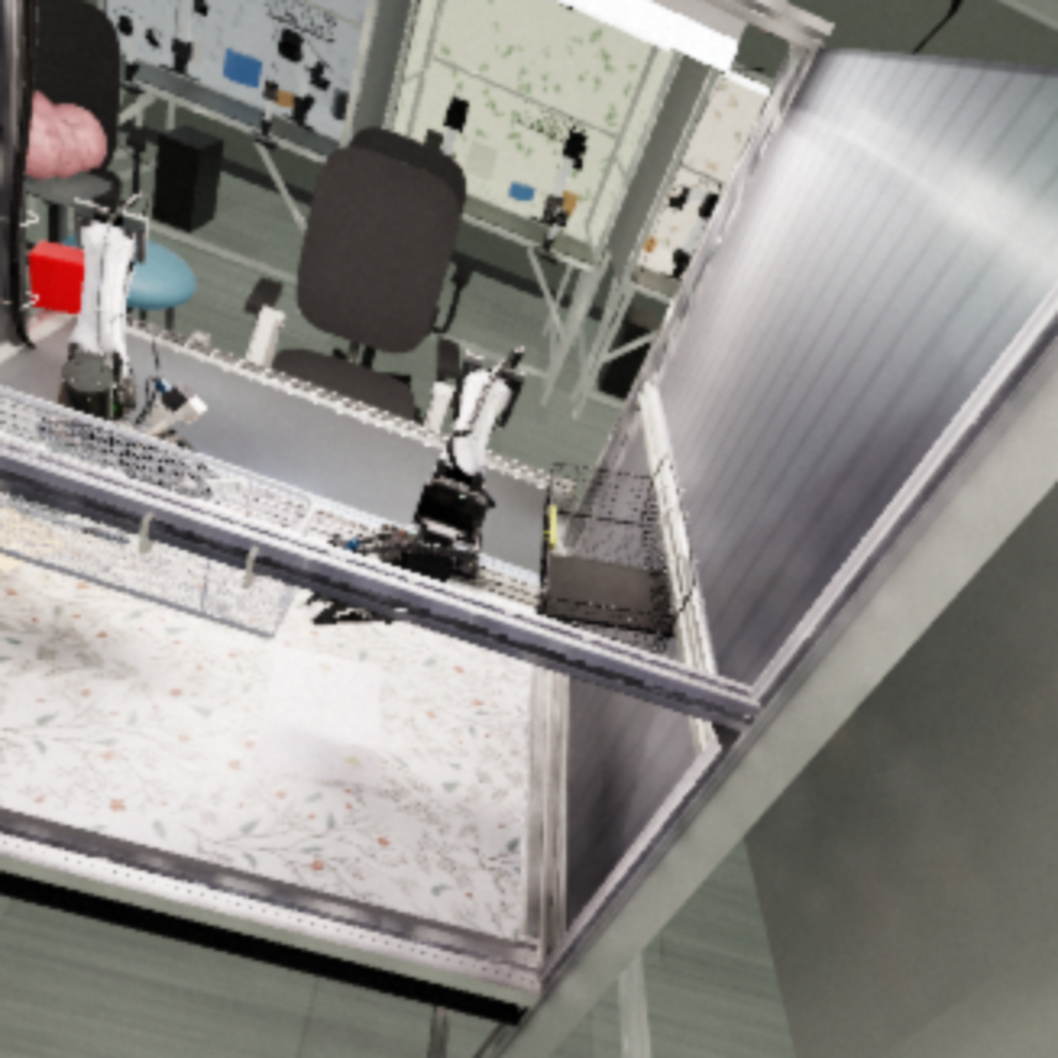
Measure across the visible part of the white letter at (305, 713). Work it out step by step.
True size: about 15.8 cm
Endpoints: (265, 706), (378, 727)
Size in the image = sqrt((378 - 265)^2 + (727 - 706)^2) = 115 px
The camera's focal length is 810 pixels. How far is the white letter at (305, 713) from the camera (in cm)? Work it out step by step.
Depth = focal length * true size / size in the image = 810 * 15.8 / 115 = 111.3 cm
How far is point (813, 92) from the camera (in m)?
1.166
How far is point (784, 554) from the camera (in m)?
0.798
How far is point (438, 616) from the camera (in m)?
0.647
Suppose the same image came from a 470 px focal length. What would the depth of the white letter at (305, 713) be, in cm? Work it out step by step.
Depth = focal length * true size / size in the image = 470 * 15.8 / 115 = 64.6 cm
